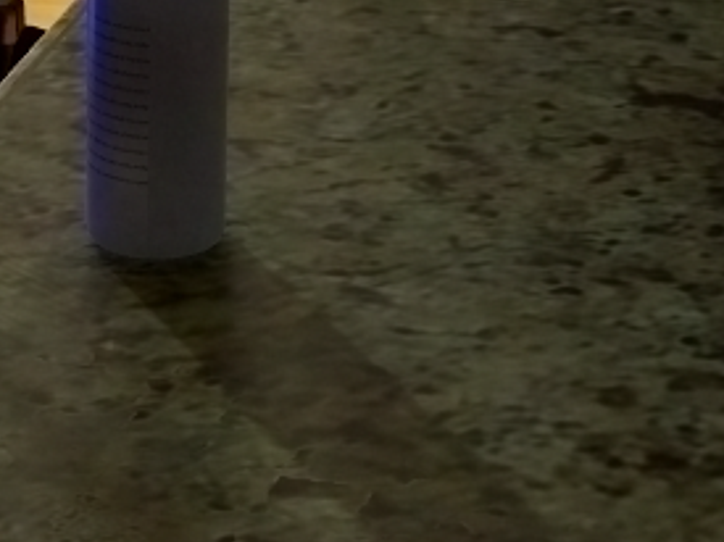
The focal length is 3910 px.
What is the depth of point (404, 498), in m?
0.873
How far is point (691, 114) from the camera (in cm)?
106.5
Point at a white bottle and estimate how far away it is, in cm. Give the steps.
Location: (143, 46)
Edge pixels: (87, 94), (229, 94)
Size in pixels = 229 − 87 = 142 px
Actual size ≈ 3.6 cm
Distance from the camera = focal length × actual size / size in pixels = 3910 × 3.6 / 142 = 99.1 cm
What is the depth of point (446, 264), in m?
0.985
